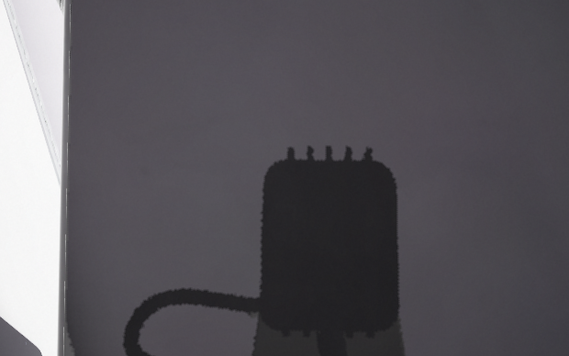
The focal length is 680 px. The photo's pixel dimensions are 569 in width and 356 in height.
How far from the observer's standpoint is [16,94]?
63.2cm

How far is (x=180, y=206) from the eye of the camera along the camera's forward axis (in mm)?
92

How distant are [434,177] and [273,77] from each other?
0.025m

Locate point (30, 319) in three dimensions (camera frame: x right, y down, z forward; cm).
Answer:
(-19.4, 10.9, 52.3)

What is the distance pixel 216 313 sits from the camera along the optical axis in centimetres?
9.0

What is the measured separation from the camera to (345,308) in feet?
0.292

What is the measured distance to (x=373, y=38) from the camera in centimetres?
9.1

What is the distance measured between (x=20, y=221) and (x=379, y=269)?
20.56 inches

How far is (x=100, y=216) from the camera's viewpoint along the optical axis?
92mm

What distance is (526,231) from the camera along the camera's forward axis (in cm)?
8.8

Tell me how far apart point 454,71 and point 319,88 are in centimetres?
1.8

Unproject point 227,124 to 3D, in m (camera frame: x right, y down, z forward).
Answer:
(-0.008, -0.007, 0.092)

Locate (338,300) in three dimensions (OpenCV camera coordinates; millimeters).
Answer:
(7, 16, 89)

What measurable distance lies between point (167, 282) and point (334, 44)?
1.53 inches

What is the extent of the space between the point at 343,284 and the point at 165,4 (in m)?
0.045

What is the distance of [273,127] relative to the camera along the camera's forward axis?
0.091 m

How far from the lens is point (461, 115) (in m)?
0.090
